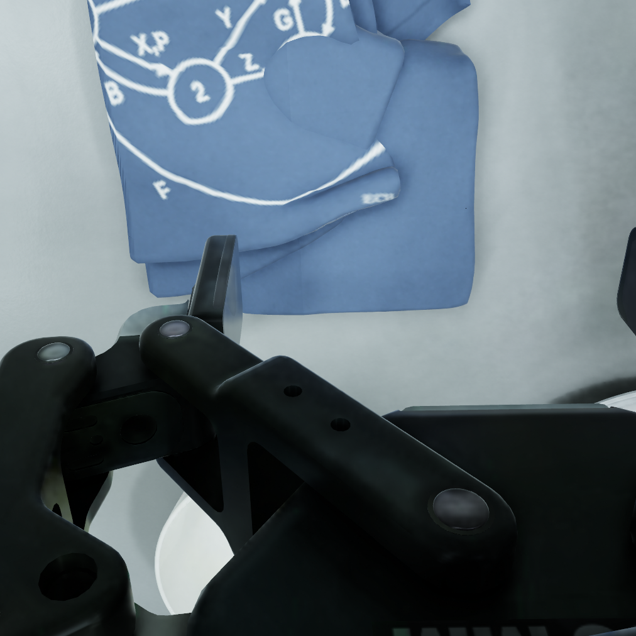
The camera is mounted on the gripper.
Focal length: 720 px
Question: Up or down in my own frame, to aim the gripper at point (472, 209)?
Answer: It's down.

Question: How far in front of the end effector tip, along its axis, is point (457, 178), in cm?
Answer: That'd be 17.1 cm.

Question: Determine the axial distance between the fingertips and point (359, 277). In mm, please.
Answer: 172 mm along the approach axis.

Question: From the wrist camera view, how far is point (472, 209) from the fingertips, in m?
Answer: approx 0.194 m

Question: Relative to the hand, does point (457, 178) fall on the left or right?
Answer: Hmm, right.

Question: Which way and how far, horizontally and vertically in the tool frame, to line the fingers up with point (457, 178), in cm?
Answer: Move 4.8 cm to the right and 4.6 cm down.

